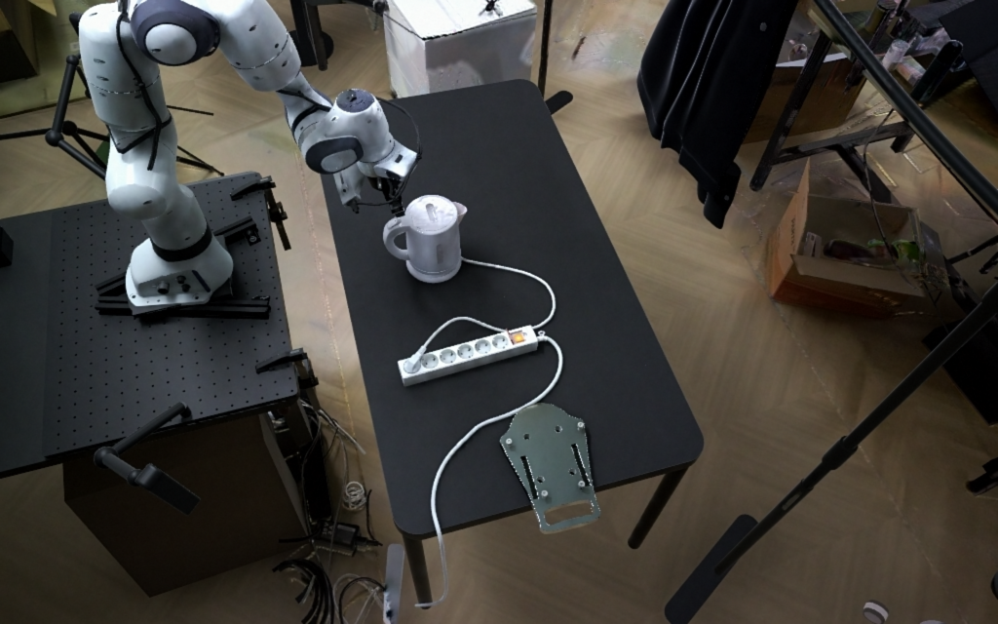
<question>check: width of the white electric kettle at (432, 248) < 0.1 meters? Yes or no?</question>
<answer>No.</answer>
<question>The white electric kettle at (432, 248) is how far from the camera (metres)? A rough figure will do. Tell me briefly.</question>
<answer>1.8 meters from the camera.</answer>
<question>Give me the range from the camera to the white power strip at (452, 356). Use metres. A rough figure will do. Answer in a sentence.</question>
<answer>It's about 1.7 meters away.</answer>
